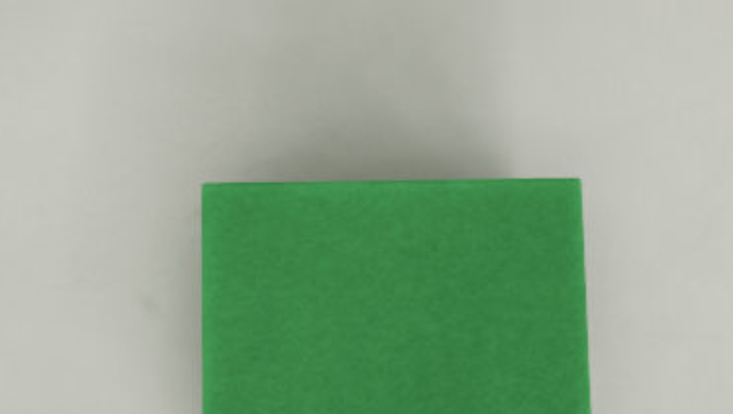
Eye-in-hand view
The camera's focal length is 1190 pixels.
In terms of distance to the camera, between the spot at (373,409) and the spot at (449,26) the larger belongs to the spot at (449,26).
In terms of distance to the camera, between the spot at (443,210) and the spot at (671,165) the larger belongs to the spot at (671,165).
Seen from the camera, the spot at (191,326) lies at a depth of 202 mm.
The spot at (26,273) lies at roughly 203 mm from the camera.
